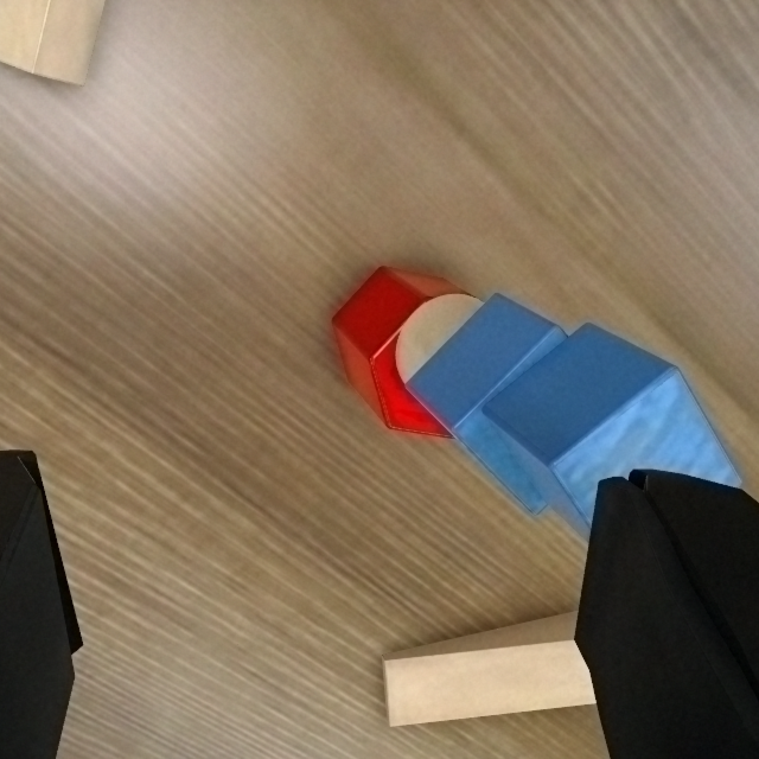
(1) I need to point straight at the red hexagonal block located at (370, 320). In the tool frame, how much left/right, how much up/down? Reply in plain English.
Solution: It's 13 mm to the right and 51 mm down.
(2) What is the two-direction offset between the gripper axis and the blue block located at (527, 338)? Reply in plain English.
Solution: The alignment correction needed for the blue block located at (527, 338) in the gripper's own frame is 40 mm to the right and 24 mm down.
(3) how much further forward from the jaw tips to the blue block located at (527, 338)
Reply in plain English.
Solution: About 89 mm.
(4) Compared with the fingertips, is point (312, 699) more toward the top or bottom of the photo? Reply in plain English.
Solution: Point (312, 699) is nearer the bottom of the photo than the fingertips.
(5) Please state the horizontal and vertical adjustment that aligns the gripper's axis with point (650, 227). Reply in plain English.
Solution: To line the gripper up with point (650, 227) in its own frame, it should move 104 mm to the right and 44 mm down.
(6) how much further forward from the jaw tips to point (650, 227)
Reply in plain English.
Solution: About 201 mm.
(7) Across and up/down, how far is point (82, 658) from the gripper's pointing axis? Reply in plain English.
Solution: The sideways and vertical offset from the gripper's axis to point (82, 658) is 76 mm to the left and 162 mm down.
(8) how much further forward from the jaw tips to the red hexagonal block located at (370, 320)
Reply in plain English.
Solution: About 151 mm.
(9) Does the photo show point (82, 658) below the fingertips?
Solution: Yes.
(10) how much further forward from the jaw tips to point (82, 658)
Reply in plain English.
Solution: About 133 mm.
